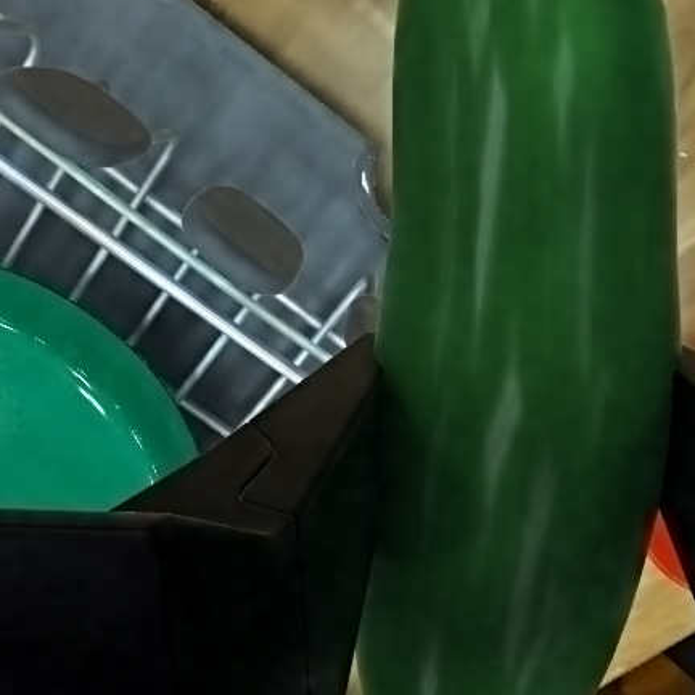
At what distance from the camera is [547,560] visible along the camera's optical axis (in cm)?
8.8

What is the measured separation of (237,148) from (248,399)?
11.9cm

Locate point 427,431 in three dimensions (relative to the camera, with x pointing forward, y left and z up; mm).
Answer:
(87, -9, -9)

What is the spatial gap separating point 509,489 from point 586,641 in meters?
0.02

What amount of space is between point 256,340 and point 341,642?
0.534 ft

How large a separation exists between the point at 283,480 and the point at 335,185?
25.9 cm

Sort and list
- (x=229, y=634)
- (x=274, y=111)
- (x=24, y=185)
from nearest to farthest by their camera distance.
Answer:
(x=229, y=634) < (x=24, y=185) < (x=274, y=111)

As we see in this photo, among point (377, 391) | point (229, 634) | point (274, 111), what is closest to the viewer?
point (229, 634)

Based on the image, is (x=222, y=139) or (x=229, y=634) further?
(x=222, y=139)

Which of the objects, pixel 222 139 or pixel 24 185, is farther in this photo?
pixel 222 139

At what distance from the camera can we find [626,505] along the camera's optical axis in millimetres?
90

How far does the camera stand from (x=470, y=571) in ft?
0.29

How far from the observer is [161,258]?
33.9cm

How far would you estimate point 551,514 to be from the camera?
0.282ft

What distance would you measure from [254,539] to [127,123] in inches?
8.24

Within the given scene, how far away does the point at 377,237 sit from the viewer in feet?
1.05

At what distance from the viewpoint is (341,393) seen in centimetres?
8.5

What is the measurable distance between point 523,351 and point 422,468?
1.9 cm

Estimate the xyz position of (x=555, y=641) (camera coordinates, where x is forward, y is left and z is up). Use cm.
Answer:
(9.2, -2.5, -3.4)

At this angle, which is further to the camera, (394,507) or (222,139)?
(222,139)

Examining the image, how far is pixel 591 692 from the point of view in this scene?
101 millimetres

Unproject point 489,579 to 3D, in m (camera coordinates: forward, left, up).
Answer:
(0.089, -0.016, -0.026)

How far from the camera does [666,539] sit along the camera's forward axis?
13.55 inches
